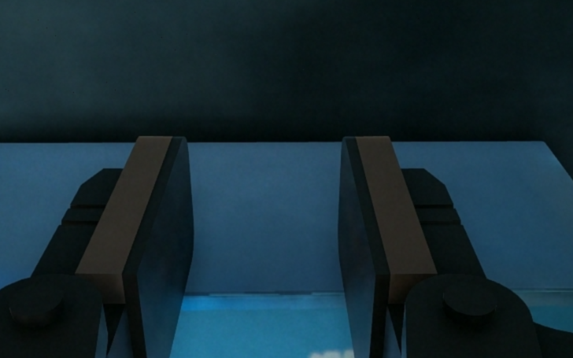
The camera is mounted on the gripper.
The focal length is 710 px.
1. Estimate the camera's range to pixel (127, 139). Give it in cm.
I'd estimate 15.6 cm.
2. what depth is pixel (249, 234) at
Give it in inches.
Roughly 4.8 in from the viewpoint.
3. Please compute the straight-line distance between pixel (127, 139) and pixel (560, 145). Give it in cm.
About 9.5 cm apart.
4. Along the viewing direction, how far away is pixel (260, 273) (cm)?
The depth is 11.3 cm.
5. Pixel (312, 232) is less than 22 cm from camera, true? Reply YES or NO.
YES
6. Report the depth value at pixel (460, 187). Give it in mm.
136 mm.
